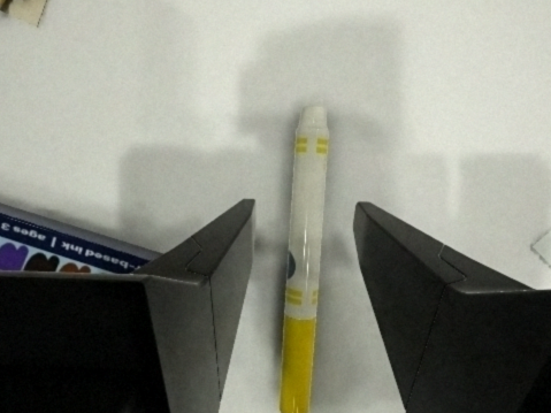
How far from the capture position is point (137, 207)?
16.1 centimetres

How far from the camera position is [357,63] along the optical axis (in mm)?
151

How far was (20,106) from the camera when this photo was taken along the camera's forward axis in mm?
159

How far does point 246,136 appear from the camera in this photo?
156 mm

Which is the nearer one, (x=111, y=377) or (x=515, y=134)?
(x=111, y=377)

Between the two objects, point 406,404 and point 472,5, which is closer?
point 406,404

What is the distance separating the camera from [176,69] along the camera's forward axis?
154mm

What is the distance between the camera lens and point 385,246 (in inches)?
3.33

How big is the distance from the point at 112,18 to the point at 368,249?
0.156 meters

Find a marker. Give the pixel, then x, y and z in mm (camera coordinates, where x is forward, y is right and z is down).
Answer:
[313, 143], at (140, 16, -27)

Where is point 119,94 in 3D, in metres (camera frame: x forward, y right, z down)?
(0.156, -0.075, -0.054)

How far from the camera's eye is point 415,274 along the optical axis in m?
0.071

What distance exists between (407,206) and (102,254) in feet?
0.453

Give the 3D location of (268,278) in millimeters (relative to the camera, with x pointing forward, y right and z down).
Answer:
(161, -4, 34)

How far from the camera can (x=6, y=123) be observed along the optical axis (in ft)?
0.526

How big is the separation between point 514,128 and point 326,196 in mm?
88

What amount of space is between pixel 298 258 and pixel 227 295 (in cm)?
7.2

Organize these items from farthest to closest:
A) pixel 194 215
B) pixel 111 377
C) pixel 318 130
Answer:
1. pixel 194 215
2. pixel 318 130
3. pixel 111 377
